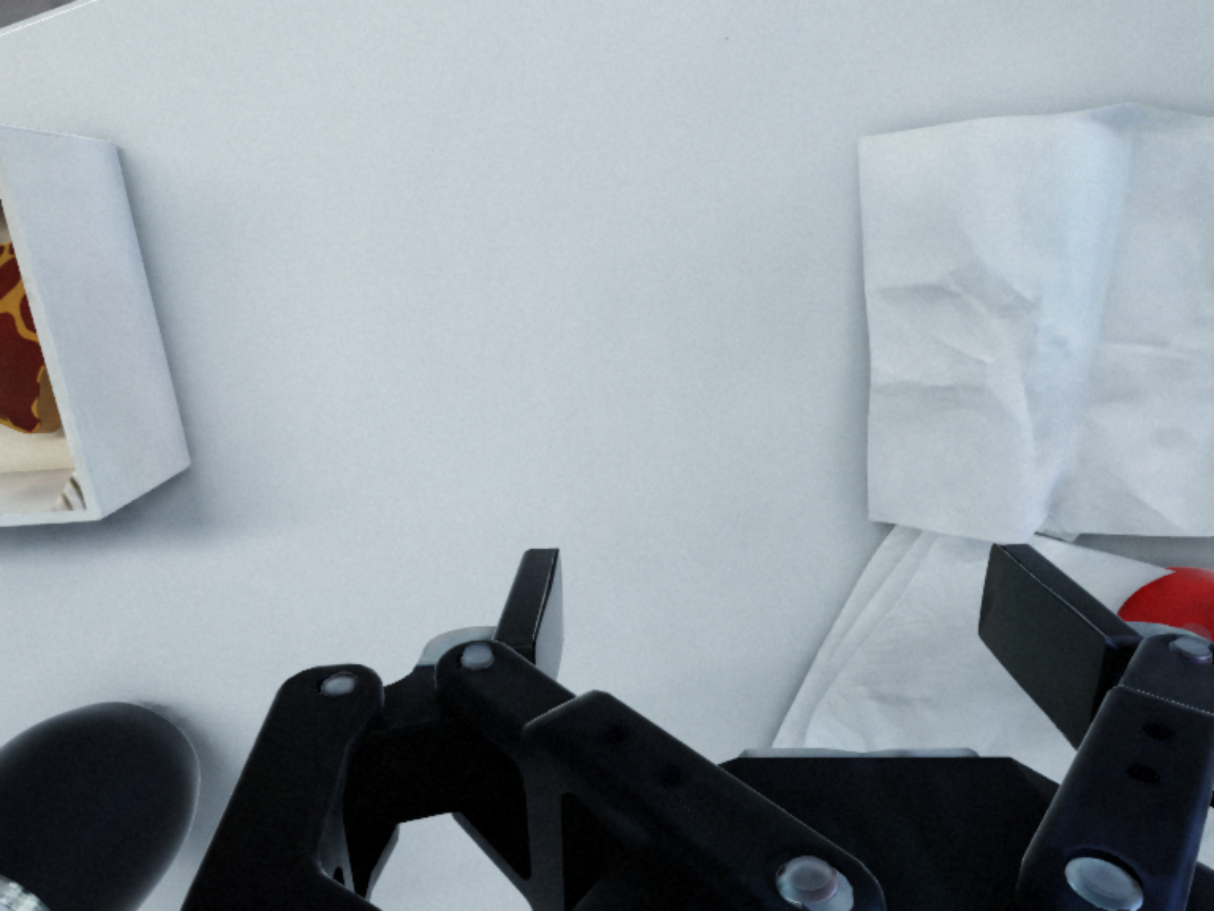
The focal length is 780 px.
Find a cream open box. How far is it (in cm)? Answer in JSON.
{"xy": [54, 176], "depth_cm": 26.4}
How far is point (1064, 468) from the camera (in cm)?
31.9
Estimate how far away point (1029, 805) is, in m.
0.09
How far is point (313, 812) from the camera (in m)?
0.08
